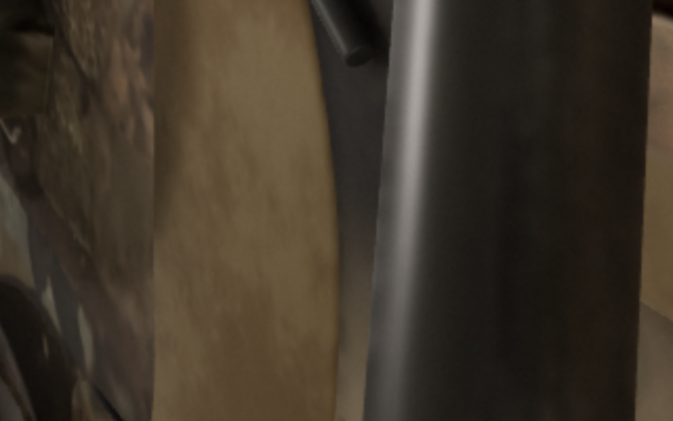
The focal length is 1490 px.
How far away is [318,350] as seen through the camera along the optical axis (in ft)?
1.705

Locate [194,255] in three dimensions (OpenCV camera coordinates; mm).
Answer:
(-57, 18, 615)

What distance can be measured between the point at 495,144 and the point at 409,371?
0.041ft

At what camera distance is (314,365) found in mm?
525

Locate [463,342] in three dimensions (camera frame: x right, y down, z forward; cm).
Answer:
(0.6, 0.6, 7.3)

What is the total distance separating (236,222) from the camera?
0.569 meters

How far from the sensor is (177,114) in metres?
0.608

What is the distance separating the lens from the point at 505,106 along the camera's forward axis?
0.071 m

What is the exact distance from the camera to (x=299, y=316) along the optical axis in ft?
1.738

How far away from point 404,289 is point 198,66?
1.679 ft

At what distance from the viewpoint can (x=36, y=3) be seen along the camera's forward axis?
760mm

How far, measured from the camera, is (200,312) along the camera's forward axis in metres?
0.618

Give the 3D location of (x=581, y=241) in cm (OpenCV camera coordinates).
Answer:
(1.2, 0.2, 7.2)

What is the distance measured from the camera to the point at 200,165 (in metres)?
0.594
